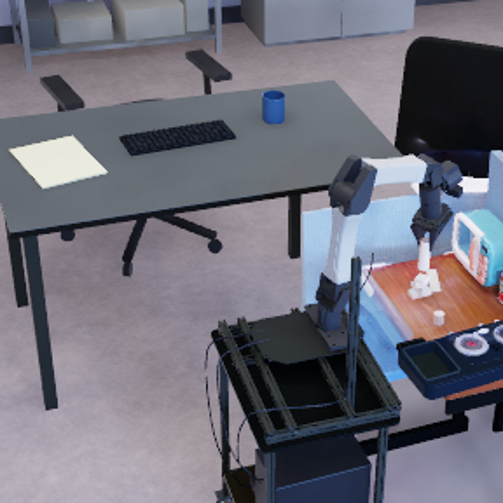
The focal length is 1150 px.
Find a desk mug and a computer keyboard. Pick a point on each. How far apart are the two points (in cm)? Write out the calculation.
Desk mug: pixel (271, 110), depth: about 393.8 cm
Computer keyboard: pixel (168, 138), depth: about 379.7 cm
Gap in the image plane: about 34.2 cm
Depth gap = 393.8 - 379.7 = 14.1 cm
Total distance = sqrt(gap in the image plane^2 + depth gap^2) = sqrt(34.2^2 + 14.1^2) = 37.0 cm
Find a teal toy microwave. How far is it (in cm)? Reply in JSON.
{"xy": [495, 247], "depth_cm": 317.3}
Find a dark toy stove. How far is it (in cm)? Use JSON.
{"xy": [486, 360], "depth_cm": 290.0}
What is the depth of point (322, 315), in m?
2.948
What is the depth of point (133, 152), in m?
3.702
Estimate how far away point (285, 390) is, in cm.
286.4
